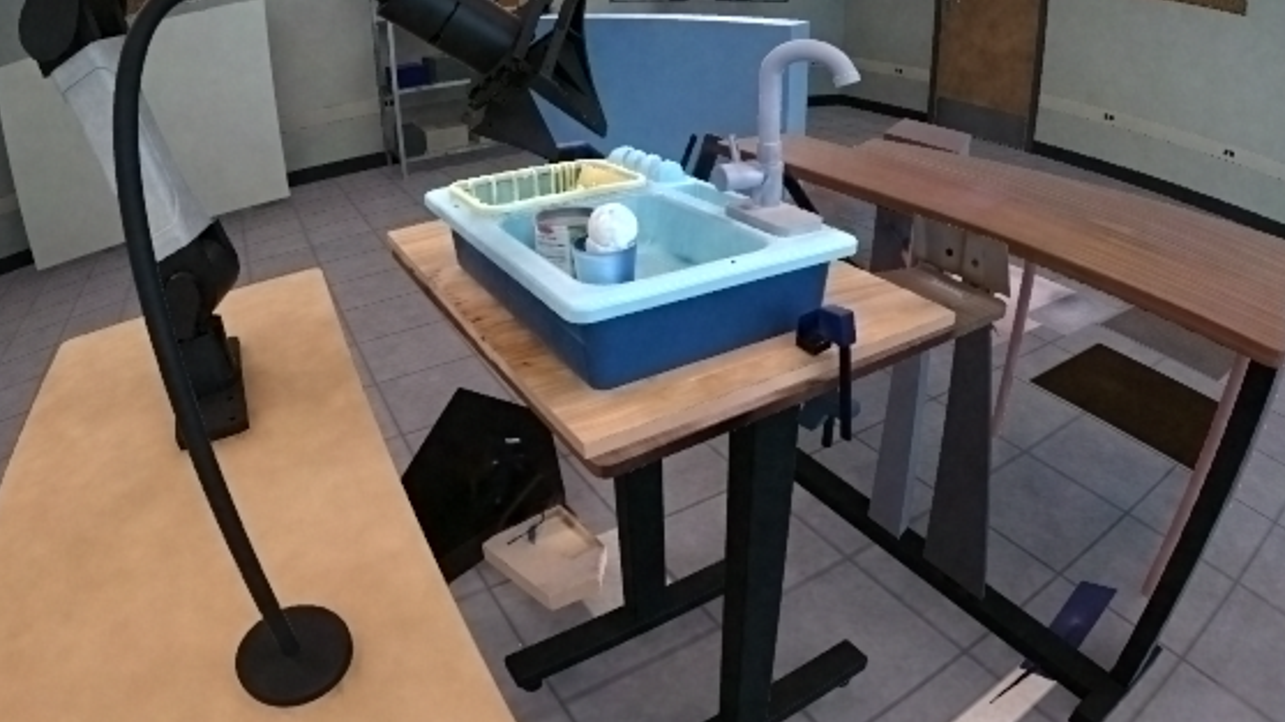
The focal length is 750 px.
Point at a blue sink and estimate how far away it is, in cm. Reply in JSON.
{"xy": [663, 319], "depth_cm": 55.2}
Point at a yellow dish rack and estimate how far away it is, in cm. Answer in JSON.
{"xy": [603, 181], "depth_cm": 79.3}
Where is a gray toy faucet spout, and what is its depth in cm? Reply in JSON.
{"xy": [785, 51], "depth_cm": 58.1}
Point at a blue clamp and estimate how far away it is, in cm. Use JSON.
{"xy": [815, 411], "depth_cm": 63.2}
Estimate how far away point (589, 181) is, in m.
0.815
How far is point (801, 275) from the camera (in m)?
0.614
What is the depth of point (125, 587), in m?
0.389
